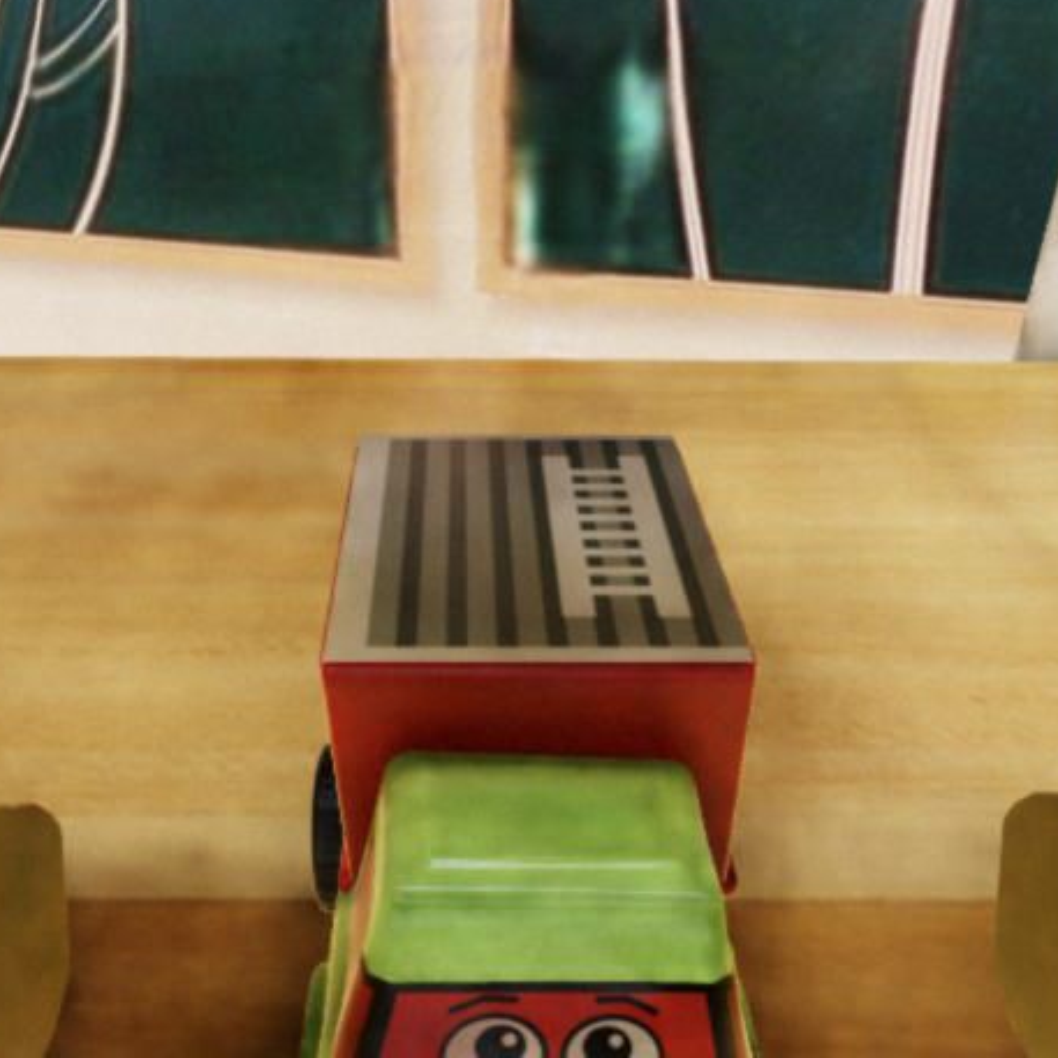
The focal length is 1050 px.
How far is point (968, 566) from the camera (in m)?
0.135
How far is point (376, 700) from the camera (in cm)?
6.1
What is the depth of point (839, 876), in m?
0.092
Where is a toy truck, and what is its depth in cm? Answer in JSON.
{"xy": [575, 850], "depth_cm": 5.6}
